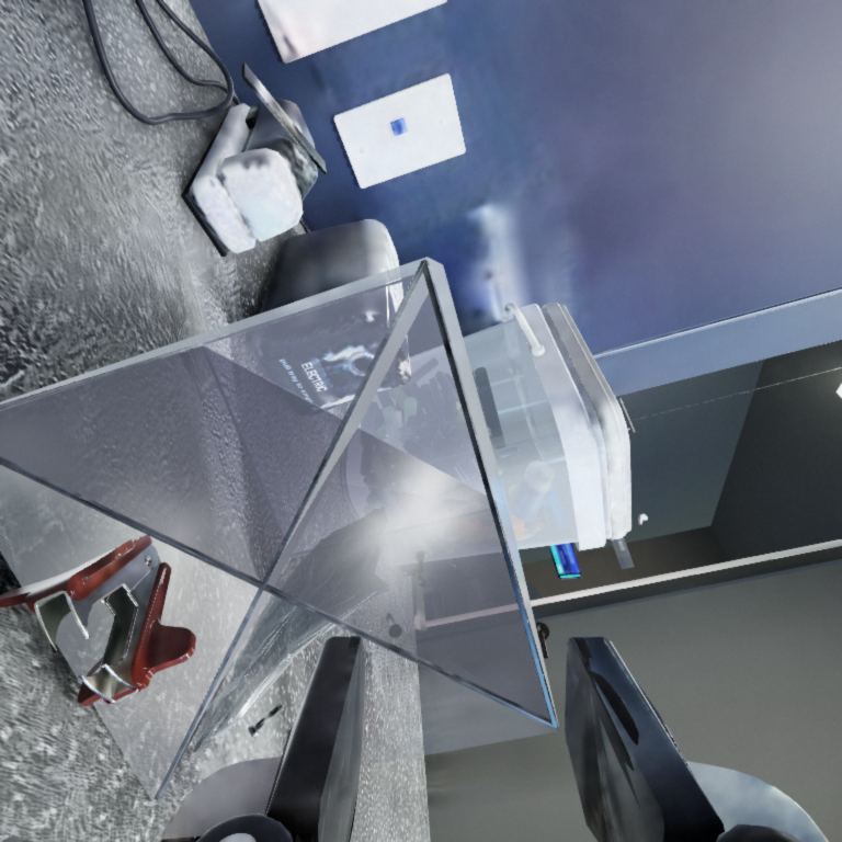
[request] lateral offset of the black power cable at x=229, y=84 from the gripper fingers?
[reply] Left: 15.1 centimeters
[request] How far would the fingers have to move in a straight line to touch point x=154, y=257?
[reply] 26.8 centimeters
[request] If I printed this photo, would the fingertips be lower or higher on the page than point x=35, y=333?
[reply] Lower
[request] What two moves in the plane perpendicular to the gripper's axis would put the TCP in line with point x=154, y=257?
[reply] Left: 15.4 centimeters; up: 11.8 centimeters
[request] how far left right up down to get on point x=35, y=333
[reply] Left: 15.3 centimeters; up: 7.2 centimeters
